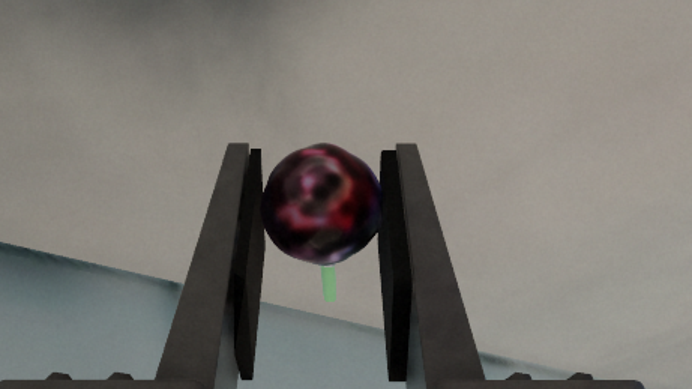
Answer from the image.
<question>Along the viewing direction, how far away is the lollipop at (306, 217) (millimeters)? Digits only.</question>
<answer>165</answer>
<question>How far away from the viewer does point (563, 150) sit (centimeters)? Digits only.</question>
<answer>31.5</answer>
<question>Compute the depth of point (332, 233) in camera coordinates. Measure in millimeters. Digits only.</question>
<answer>166</answer>
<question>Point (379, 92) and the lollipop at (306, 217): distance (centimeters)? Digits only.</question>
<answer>10.5</answer>
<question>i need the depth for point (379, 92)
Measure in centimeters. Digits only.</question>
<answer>26.3</answer>
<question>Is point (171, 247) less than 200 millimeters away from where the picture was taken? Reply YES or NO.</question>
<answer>NO</answer>
